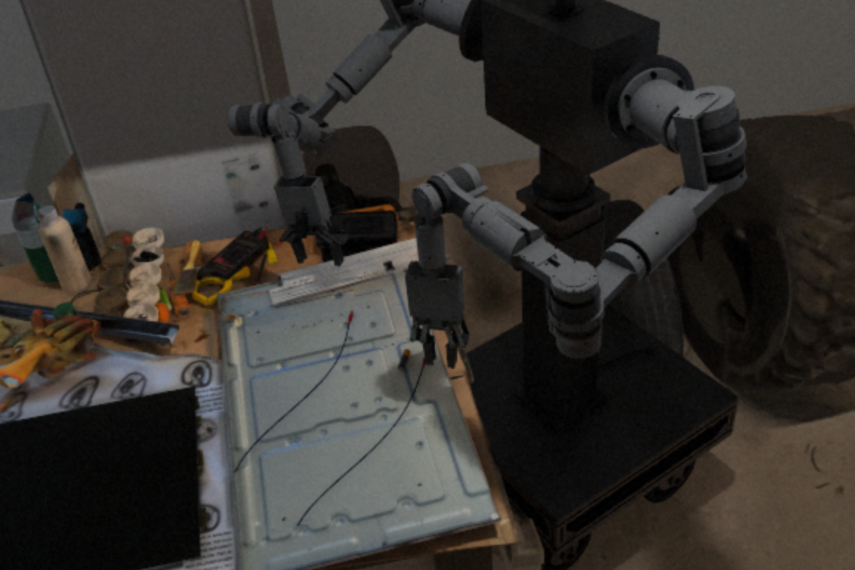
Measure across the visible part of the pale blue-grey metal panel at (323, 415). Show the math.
Physical size ≈ 42.9 cm
Opposite edges: (229, 439), (451, 383)
Size in pixels = √((451 − 229)² + (439 − 383)²) = 229 px
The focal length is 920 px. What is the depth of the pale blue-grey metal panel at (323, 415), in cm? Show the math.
Distance = focal length × physical size ÷ size in pixels = 920 × 42.9 ÷ 229 = 172.3 cm
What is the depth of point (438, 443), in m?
1.660
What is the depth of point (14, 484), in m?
1.704
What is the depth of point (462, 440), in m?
1.655
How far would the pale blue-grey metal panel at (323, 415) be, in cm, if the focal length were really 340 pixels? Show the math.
Distance = focal length × physical size ÷ size in pixels = 340 × 42.9 ÷ 229 = 63.7 cm
